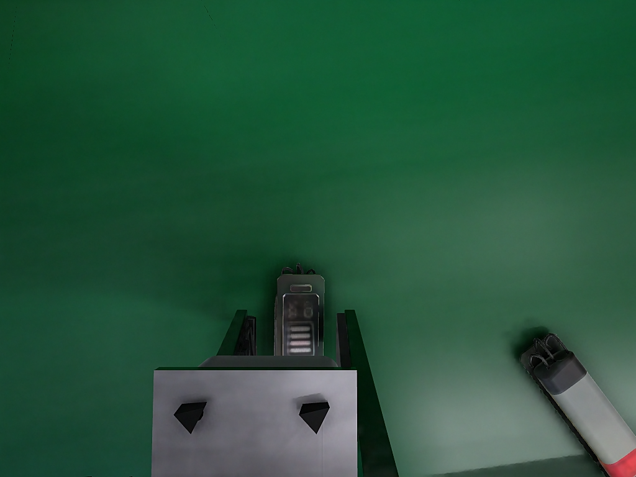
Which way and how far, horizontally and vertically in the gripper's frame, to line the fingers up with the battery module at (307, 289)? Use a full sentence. Aligning the claw with the battery module at (307, 289) in the tool frame takes 0.4 cm right and 1.4 cm up.
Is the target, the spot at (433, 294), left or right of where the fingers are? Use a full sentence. To center on the spot at (433, 294), the arm must translate right.
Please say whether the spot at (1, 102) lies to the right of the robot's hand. No.
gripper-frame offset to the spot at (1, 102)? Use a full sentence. The fingertips will meet the spot at (1, 102) after a gripper-frame move of 12.2 cm left, 8.2 cm up and 4.5 cm forward.
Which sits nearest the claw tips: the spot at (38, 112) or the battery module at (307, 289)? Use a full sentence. Of the spot at (38, 112) and the battery module at (307, 289), the manipulator's fingertips sit nearer to the battery module at (307, 289).
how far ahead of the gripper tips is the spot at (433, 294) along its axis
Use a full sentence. In the gripper's forward direction, the gap from the tips to the spot at (433, 294) measures 2.2 cm.
